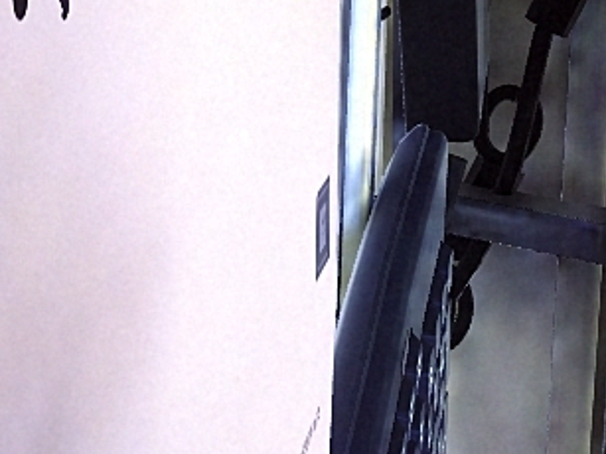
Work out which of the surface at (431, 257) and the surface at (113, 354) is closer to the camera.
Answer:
The surface at (113, 354)
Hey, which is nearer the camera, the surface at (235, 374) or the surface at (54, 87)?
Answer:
The surface at (54, 87)
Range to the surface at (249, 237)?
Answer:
198 millimeters
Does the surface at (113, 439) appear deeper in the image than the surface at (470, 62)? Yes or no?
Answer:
No
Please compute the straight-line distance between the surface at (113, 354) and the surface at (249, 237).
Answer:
65 millimeters
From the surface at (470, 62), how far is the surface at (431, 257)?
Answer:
80 millimeters
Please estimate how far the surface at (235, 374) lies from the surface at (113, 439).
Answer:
59 millimeters
